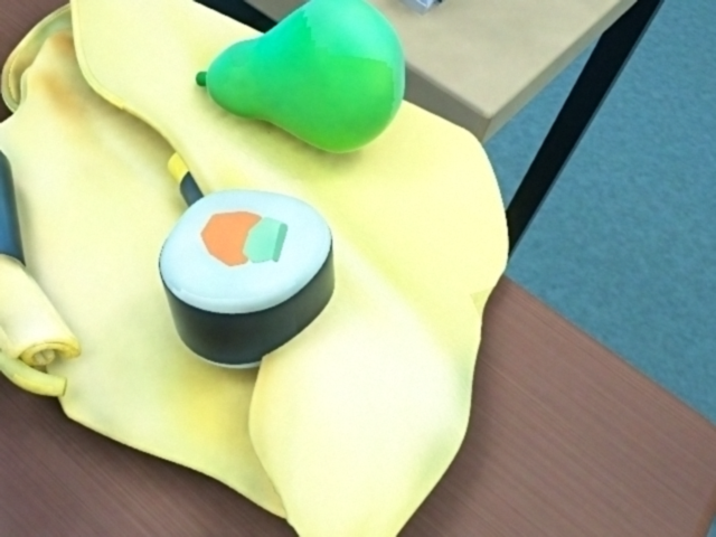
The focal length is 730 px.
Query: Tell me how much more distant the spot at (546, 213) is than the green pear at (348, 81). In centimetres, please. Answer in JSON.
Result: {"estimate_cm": 105.5}
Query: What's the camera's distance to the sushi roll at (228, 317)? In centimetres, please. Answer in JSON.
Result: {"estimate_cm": 14.5}
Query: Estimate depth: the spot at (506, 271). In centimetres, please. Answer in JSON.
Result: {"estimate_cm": 114.2}
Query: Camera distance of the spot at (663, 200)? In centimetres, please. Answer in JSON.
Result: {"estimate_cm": 131.4}
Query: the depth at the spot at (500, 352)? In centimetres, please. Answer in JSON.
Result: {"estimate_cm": 20.3}
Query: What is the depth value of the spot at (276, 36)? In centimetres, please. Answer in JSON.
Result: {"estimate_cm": 19.0}
